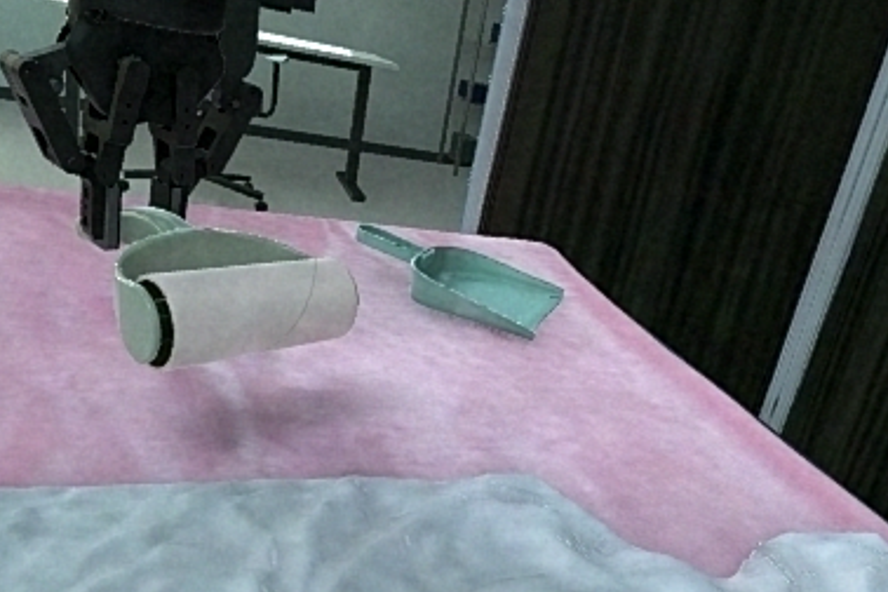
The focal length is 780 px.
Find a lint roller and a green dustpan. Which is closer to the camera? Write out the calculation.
Lint roller: pixel (247, 306), depth ≈ 36.4 cm
Green dustpan: pixel (503, 294), depth ≈ 75.5 cm
Comparison: 36.4 < 75.5
Closer: lint roller
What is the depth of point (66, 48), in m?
0.384
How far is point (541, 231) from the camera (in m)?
1.092
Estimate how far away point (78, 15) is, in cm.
38.3
